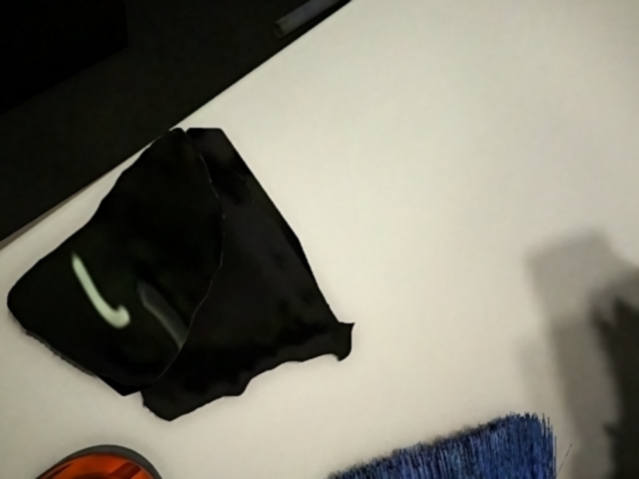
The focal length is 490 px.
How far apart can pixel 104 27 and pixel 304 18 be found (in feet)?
1.72

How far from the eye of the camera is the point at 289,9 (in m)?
1.39

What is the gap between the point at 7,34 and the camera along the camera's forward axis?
912 millimetres

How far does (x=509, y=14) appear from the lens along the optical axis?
1.329ft

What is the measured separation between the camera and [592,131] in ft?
1.31

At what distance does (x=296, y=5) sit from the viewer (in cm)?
140.5

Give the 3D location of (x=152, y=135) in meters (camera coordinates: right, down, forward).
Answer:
(-0.398, -0.248, 1.176)

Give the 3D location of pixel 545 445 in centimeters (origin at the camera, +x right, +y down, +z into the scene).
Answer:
(12.8, 11.6, 27.9)

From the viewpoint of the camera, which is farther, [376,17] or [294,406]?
[376,17]

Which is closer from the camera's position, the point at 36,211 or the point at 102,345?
the point at 102,345

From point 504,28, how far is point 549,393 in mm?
282

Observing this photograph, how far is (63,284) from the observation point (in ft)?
0.74

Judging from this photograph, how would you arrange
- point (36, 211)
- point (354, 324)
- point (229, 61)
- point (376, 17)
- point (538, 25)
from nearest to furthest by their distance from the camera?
point (354, 324) < point (376, 17) < point (538, 25) < point (36, 211) < point (229, 61)

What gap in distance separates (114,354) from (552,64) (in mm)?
390

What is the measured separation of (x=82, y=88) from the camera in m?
1.15

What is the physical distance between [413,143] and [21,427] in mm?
279

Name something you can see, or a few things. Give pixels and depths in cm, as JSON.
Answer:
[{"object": "glossy black fabric", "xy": [91, 291], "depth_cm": 22.7}]

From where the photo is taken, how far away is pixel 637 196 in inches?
15.60
